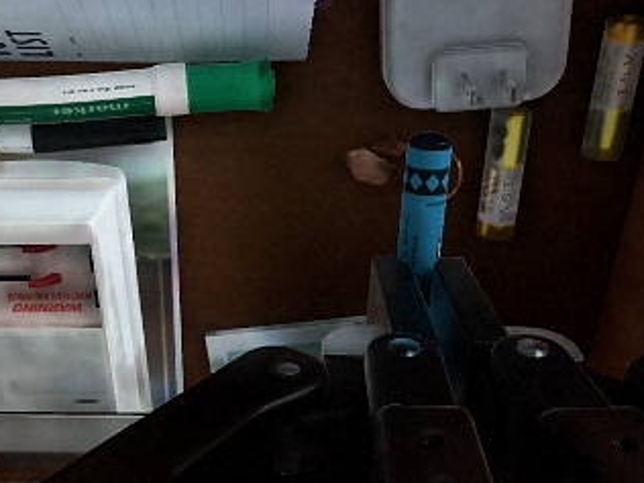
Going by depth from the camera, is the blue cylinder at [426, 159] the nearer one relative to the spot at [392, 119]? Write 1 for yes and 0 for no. 1
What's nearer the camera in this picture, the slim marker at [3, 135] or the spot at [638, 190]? Closer: the slim marker at [3, 135]
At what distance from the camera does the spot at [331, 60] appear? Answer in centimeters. It's 30.0 centimeters away.
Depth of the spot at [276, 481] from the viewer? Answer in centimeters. Looks like 12.3 centimeters.
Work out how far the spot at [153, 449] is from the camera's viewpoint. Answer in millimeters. 100 millimeters.
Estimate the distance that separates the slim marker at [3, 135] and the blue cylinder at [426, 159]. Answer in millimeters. roughly 182 millimeters
